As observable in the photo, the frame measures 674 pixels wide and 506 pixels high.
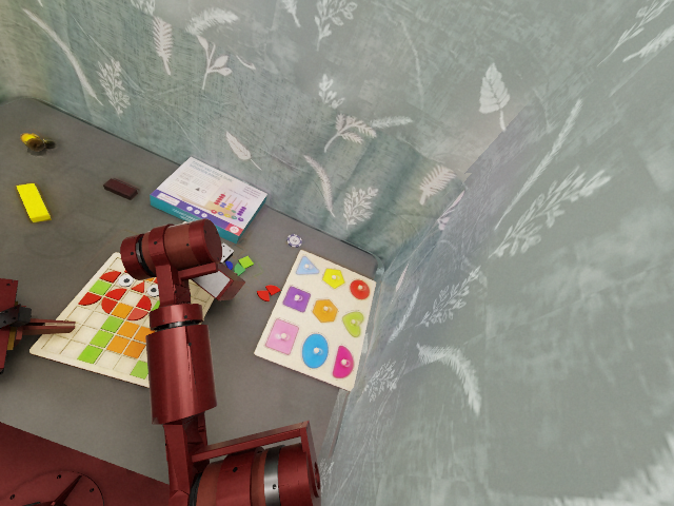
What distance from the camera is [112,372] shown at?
20.93 inches

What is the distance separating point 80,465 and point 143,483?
16.7 cm

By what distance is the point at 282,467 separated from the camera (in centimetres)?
30.4

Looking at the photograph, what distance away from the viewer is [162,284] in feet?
1.186

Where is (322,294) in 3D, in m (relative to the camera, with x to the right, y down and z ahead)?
(-0.035, 0.101, 0.754)

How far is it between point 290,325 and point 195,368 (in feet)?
1.164

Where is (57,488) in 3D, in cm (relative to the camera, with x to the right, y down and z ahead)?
(-70.1, 59.0, 77.6)

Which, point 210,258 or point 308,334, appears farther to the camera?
point 308,334

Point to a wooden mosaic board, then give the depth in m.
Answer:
[65, 349], 0.530 m

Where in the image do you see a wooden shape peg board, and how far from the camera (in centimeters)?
[336, 332], 71.3 centimeters

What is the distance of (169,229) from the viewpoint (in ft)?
1.233

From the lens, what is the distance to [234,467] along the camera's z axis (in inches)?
12.12

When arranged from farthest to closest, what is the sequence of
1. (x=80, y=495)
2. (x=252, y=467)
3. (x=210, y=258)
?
(x=80, y=495) > (x=210, y=258) > (x=252, y=467)

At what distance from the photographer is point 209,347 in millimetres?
363

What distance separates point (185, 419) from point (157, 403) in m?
0.033

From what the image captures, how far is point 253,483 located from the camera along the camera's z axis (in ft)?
0.978

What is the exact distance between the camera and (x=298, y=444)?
0.329 m

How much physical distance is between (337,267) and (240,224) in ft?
0.872

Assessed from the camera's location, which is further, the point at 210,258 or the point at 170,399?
the point at 210,258
